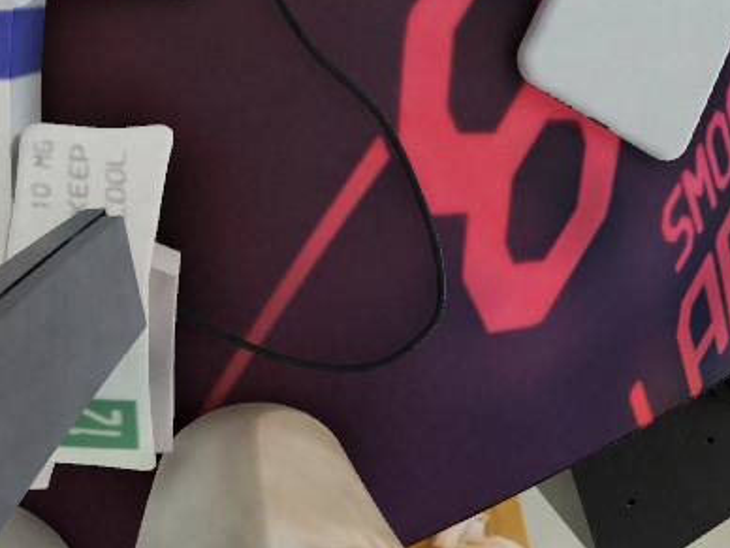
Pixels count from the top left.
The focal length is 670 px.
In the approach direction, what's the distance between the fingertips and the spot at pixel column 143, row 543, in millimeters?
Roughly 26 millimeters
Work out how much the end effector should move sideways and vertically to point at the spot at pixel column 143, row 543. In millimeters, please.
78 millimeters left, then 87 millimeters down
